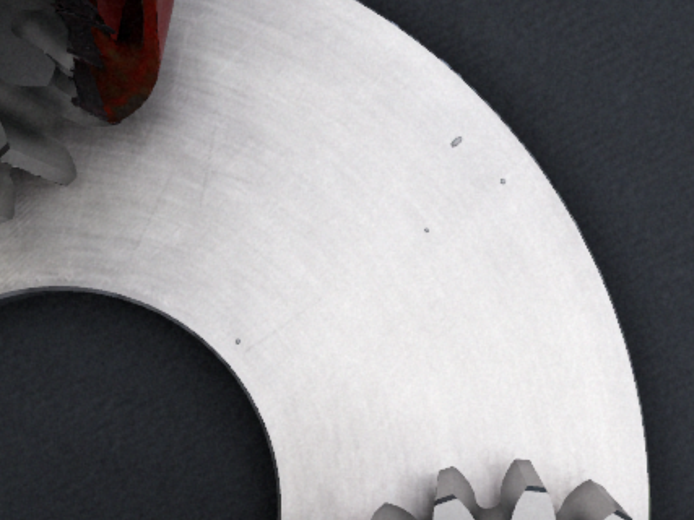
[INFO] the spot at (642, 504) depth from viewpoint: 14.3 centimetres.
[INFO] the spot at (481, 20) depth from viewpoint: 15.6 centimetres.
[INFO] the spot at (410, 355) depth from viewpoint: 14.6 centimetres.
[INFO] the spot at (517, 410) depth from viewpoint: 14.5 centimetres.
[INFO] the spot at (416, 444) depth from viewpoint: 14.6 centimetres.
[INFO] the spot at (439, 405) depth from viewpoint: 14.6 centimetres.
